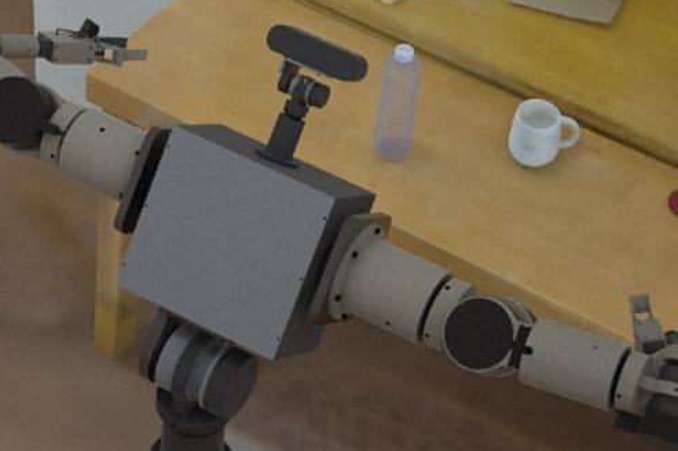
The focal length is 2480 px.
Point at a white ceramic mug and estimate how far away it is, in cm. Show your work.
Location: (542, 129)
Opposite edges: (519, 162), (558, 109)
Size in pixels = sqrt((558 - 519)^2 + (162 - 109)^2) = 66 px
Actual size: about 11.8 cm
Depth = focal length * actual size / size in pixels = 2480 * 11.8 / 66 = 443.4 cm
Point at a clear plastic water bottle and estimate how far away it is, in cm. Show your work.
Location: (395, 110)
Opposite edges: (378, 103), (415, 108)
Size in pixels = sqrt((415 - 378)^2 + (108 - 103)^2) = 37 px
Actual size: about 6.7 cm
Depth = focal length * actual size / size in pixels = 2480 * 6.7 / 37 = 449.1 cm
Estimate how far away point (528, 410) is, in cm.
511.4
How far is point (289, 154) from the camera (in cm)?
377.2
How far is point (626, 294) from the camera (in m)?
4.315
